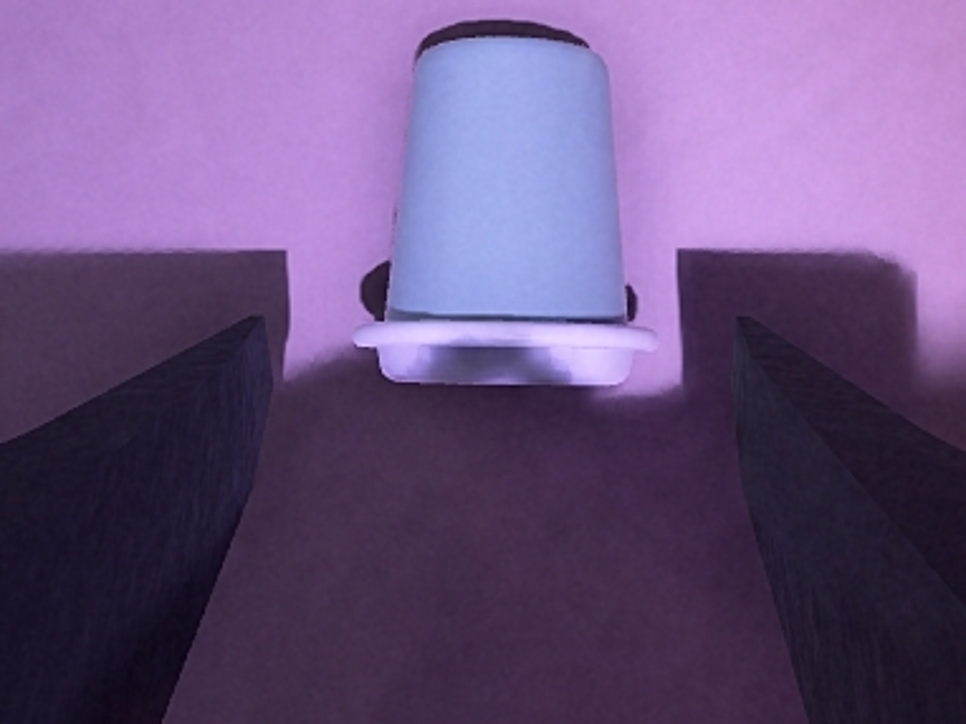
how much distance between gripper fingers and the small container
(Unit: mm) Reply in plain English. Straight-line range from the fingertips to the small container: 18 millimetres.
